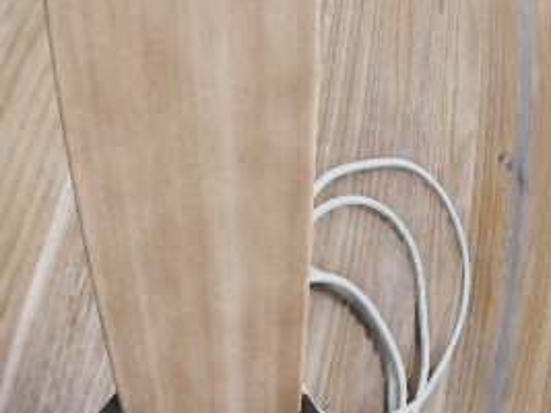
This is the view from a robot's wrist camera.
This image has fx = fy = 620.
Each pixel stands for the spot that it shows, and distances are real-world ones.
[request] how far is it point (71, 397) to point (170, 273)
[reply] 159 mm
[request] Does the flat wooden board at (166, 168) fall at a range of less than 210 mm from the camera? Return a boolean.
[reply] true
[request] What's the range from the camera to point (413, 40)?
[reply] 404 mm
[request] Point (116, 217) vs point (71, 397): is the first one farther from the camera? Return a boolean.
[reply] false
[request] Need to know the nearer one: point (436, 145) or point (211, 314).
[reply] point (211, 314)
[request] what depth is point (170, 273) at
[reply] 107 mm
